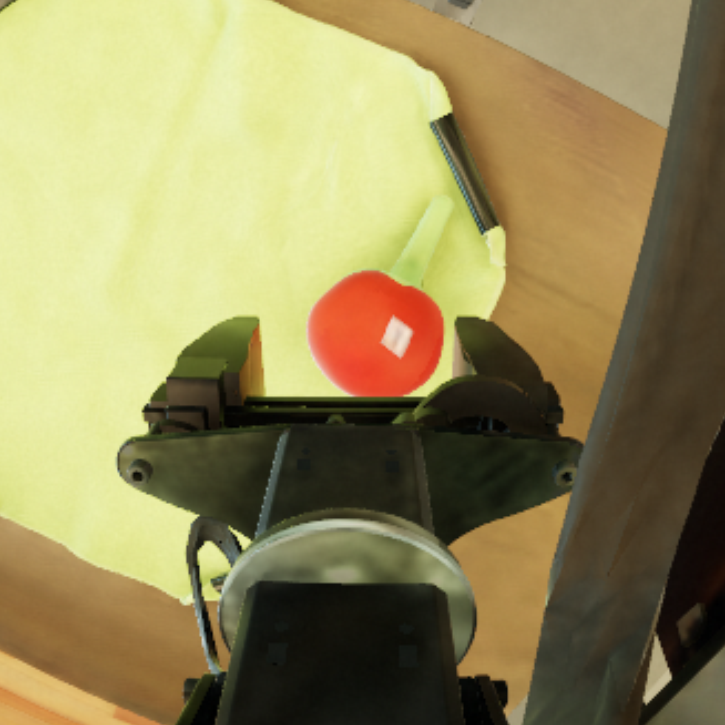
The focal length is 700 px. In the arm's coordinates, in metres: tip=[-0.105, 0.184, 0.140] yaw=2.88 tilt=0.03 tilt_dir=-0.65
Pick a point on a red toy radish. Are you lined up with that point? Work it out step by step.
Red toy radish: at (375, 342)
Spot straight below the gripper: (364, 309)
Error right in the picture ~ 0.005 m
Error up in the picture ~ -0.010 m
Picture right, in the arm's axes = (cos(yaw), sin(yaw)) = (cos(2.88), sin(2.88)) = (-0.966, 0.259)
Picture up, in the arm's axes = (-sin(yaw), cos(yaw)) = (-0.259, -0.966)
Move = error right * picture right + error up * picture up = 0.005 * (-0.966, 0.259) + (-0.010) * (-0.259, -0.966) = (-0.002, 0.011) m
Goal = tip + move = (-0.105, 0.184) + (-0.002, 0.011) = (-0.107, 0.195) m
Distance to move = sqrt((-0.002)**2 + 0.011**2) = 0.011 m
Lined up (within 0.02 m)? 0.011 < 0.02, so yes
